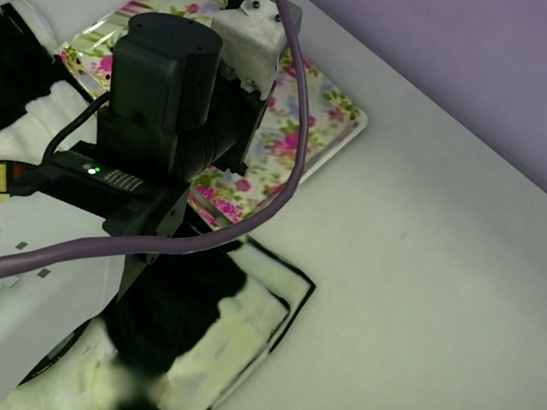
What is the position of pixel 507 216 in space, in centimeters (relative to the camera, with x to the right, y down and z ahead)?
(26.1, 1.4, 51.3)

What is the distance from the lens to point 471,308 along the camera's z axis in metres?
0.478

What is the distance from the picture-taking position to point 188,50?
268 mm

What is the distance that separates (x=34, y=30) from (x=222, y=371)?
0.436 m

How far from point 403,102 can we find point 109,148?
376 mm

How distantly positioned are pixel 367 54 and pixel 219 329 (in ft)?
1.220

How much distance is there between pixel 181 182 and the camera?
0.973 feet

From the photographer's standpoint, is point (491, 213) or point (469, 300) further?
point (491, 213)

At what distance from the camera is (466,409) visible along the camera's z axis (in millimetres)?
446

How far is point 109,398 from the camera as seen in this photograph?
41.8 centimetres

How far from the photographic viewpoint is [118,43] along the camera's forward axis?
25.3 centimetres

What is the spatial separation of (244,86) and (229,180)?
0.469 ft

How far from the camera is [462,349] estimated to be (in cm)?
46.4

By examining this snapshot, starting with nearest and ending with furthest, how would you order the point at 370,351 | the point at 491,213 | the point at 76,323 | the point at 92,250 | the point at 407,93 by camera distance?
the point at 92,250 → the point at 76,323 → the point at 370,351 → the point at 491,213 → the point at 407,93

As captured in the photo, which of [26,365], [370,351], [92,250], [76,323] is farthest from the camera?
[370,351]

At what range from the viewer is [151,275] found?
44.8cm

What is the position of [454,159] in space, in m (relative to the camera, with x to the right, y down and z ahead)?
(0.209, -0.052, 0.531)

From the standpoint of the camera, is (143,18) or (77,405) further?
(77,405)

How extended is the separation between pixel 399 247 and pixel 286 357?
0.167 meters

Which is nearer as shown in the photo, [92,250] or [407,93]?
[92,250]

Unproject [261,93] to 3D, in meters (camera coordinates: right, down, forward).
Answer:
(-0.010, -0.092, 0.378)

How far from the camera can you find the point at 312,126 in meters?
0.528

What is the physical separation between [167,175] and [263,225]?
0.211 m
